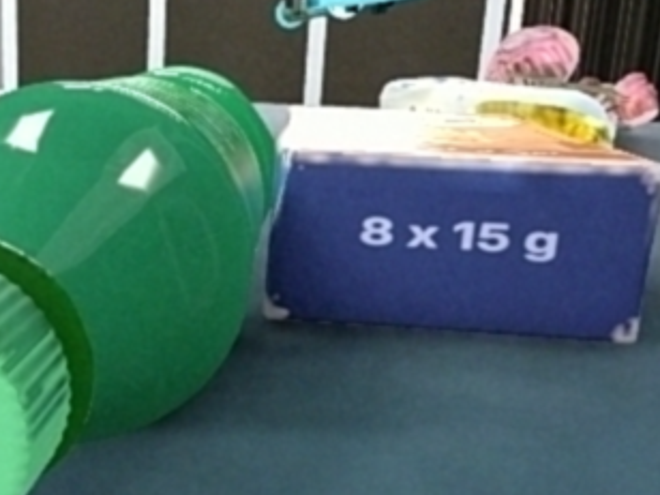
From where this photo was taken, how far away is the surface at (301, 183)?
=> 238 mm
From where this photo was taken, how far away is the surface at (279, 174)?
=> 247 mm
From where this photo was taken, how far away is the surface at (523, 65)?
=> 946 mm
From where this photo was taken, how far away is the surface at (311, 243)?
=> 242 mm
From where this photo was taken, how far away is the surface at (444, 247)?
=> 244 mm
